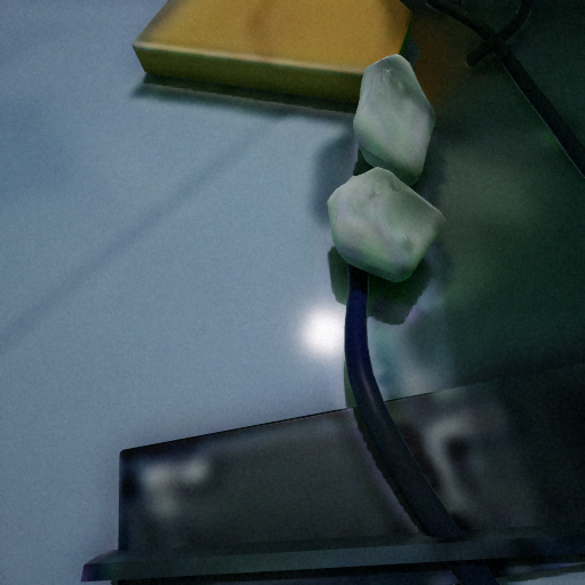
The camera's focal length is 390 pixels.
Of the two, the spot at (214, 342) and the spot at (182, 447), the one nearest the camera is the spot at (182, 447).
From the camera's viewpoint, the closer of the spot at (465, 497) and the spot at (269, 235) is the spot at (465, 497).
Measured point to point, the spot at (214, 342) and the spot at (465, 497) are 8 cm apart.
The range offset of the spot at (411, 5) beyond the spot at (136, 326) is 7 cm.
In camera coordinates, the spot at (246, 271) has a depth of 13 cm.
